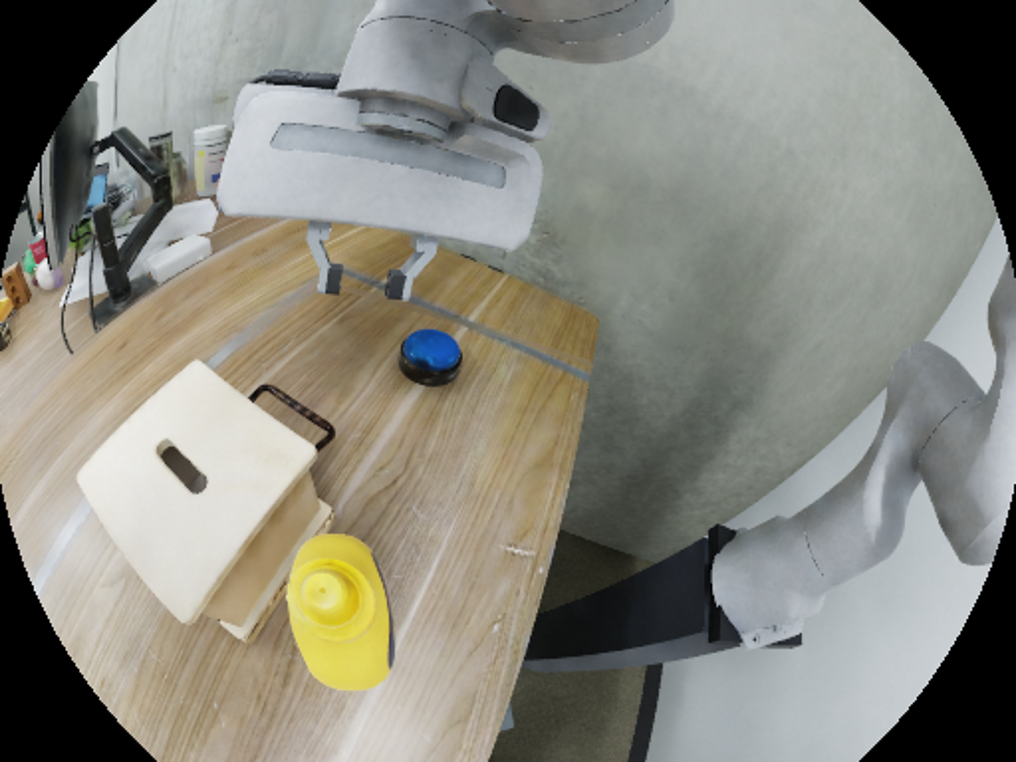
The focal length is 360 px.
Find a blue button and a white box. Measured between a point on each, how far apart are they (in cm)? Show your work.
Blue button: at (419, 350), depth ≈ 43.5 cm
White box: at (165, 270), depth ≈ 44.2 cm
Offset in the image plane ≈ 58.3 cm
Depth offset = 44.2 − 43.5 = 0.7 cm
Distance = √(offset in the image plane² + depth offset²) = √(58.3² + 0.7²) = 58.3 cm
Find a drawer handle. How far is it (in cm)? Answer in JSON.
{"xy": [253, 397], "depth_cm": 27.7}
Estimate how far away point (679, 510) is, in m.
1.061
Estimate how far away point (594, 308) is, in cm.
74.0
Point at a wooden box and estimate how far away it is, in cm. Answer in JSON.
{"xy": [253, 518], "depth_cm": 16.3}
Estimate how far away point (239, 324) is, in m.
0.409
